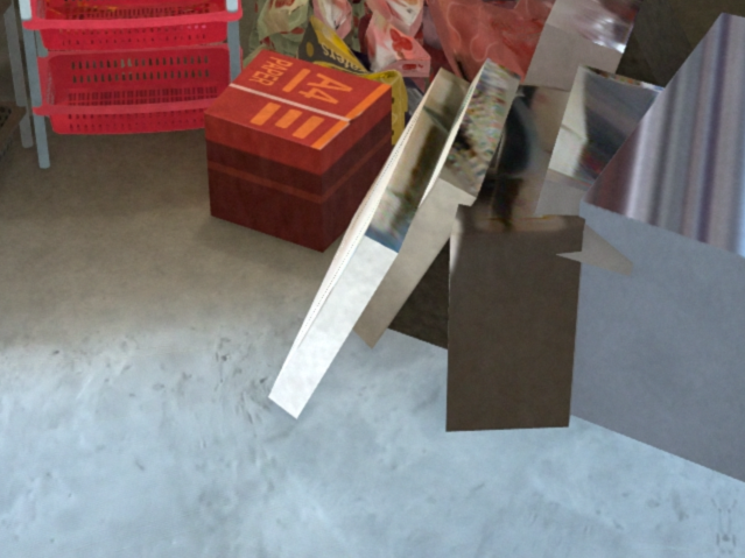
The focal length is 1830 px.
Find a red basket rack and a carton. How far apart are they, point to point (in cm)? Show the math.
Red basket rack: pixel (81, 26), depth ≈ 409.3 cm
Carton: pixel (444, 99), depth ≈ 377.9 cm
Difference across the image ≈ 84.0 cm
Depth difference = 409.3 − 377.9 = 31.4 cm
Distance = √(difference across the image² + depth difference²) = √(84.0² + 31.4²) = 89.7 cm
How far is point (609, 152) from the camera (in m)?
3.506
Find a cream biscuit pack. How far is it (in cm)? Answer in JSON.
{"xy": [288, 1], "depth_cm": 441.3}
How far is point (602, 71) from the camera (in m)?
3.723
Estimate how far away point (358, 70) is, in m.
4.387
